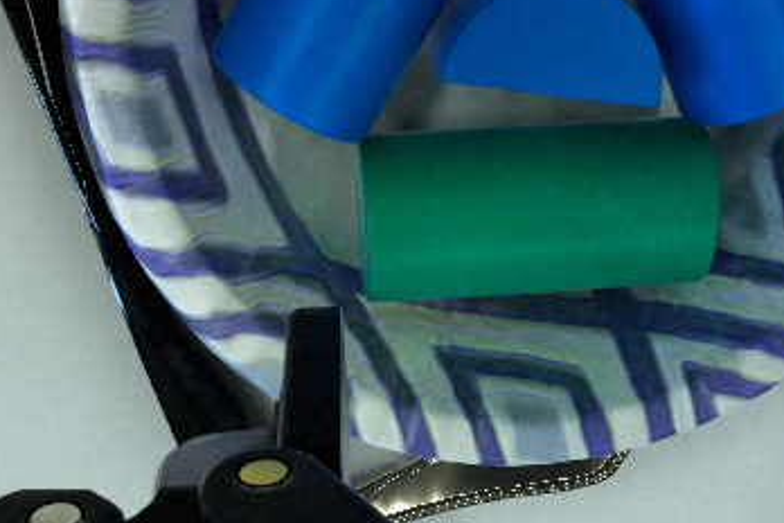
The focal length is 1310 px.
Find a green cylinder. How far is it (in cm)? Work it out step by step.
Position in the image: (598, 172)
Edges: (358, 219), (720, 196)
Size in pixels = √((720 - 358)² + (219 - 196)²) = 363 px
Physical size ≈ 6.1 cm
Distance from the camera = focal length × physical size / size in pixels = 1310 × 6.1 / 363 = 22.0 cm
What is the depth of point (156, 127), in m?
0.204
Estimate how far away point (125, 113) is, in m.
0.200
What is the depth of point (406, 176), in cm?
21.7
